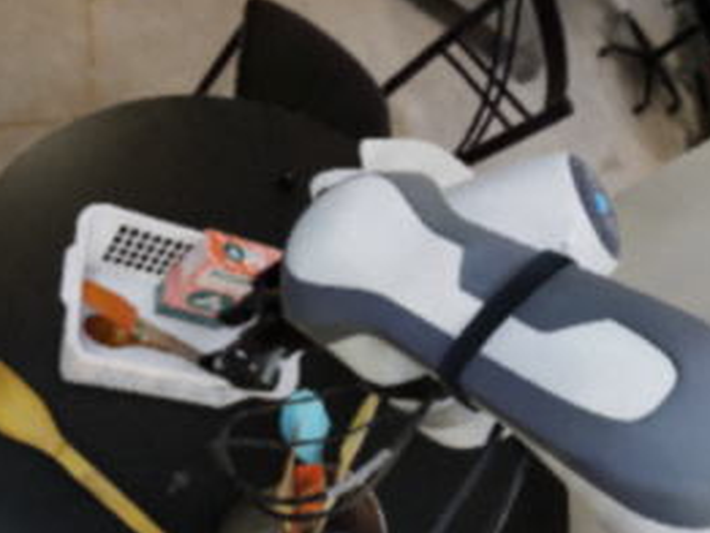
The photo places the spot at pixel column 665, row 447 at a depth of 0.20 m.
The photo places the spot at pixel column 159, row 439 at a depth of 0.76 m.
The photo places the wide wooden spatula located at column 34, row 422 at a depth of 0.67 m.
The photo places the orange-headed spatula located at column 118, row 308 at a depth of 0.74 m.
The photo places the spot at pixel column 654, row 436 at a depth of 0.21 m.
